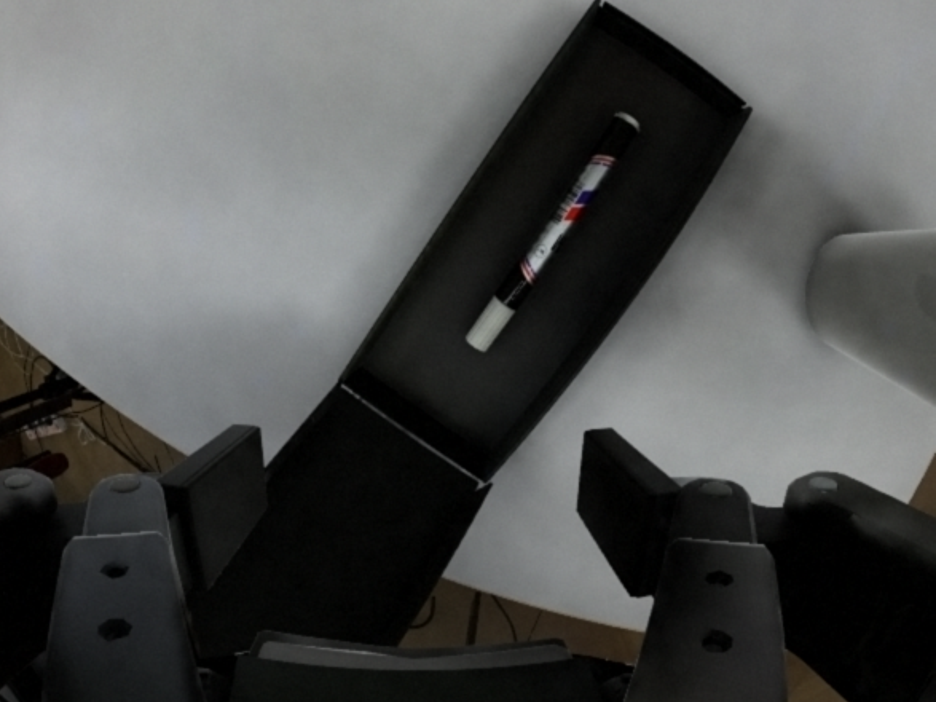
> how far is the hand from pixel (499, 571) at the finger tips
Around 23.0 cm
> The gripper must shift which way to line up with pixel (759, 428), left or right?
Right
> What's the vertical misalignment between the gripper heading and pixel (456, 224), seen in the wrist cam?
7.3 cm up
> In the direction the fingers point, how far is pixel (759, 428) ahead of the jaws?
Around 12.3 cm
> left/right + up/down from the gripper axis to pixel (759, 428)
20.6 cm right, 4.6 cm down
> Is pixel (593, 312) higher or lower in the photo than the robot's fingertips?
Higher
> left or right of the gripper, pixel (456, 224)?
Right
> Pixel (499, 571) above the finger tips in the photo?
No
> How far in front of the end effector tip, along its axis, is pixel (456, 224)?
Around 14.7 cm
